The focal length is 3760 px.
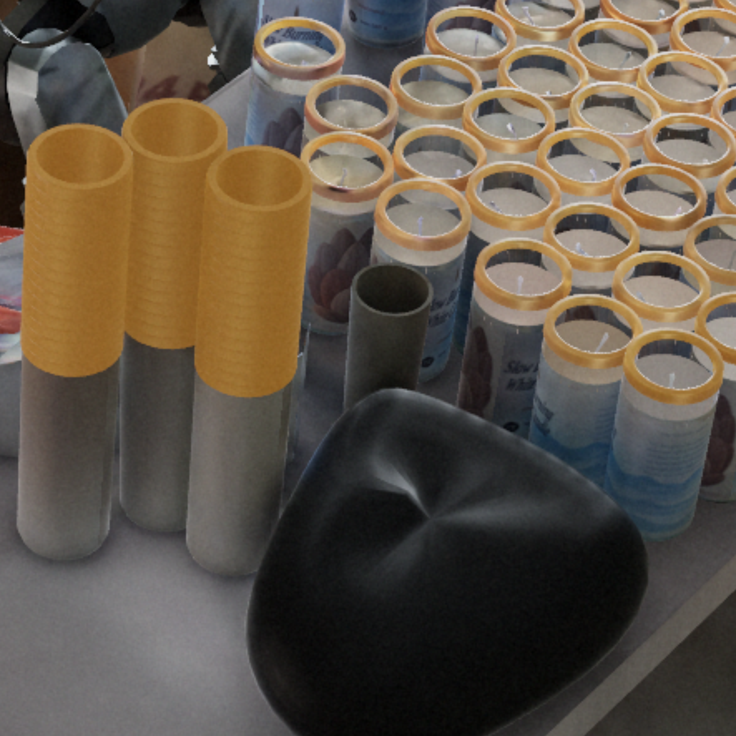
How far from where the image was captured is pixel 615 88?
2.82m

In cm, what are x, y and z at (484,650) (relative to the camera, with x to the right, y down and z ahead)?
(7.6, 18.4, 245.7)

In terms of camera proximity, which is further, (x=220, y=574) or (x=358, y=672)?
(x=220, y=574)

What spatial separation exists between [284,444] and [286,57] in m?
0.42

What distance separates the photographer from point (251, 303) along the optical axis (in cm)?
242.9

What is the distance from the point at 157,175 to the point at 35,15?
2.409 feet

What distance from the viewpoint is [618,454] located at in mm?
2624

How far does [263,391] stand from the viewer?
2.48m

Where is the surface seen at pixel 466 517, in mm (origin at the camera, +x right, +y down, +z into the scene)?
(66, 101, 2537)

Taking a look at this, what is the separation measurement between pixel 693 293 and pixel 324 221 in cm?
27.2

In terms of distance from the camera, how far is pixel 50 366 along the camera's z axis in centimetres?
247.7

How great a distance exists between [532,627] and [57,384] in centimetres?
35.1

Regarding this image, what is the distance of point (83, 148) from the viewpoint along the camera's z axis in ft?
7.97

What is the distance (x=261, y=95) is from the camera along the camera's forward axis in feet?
9.26

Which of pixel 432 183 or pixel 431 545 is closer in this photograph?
pixel 431 545

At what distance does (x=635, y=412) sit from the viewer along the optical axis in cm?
258.8
